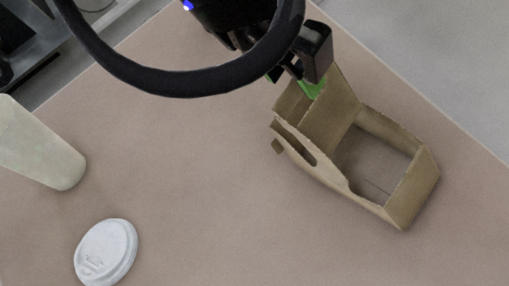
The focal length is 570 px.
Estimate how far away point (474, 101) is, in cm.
169.5
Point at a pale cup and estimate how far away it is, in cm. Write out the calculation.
Position in the image: (6, 124)
Edge pixels: (13, 171), (36, 117)
Size in the image = sqrt((36 - 13)^2 + (171 - 117)^2) = 59 px
Real size ≈ 7.7 cm
Distance = focal length * real size / size in the image = 570 * 7.7 / 59 = 74.4 cm
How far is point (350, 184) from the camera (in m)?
0.69
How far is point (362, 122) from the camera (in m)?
0.70
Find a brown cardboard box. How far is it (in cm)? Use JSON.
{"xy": [308, 130], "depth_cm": 57.0}
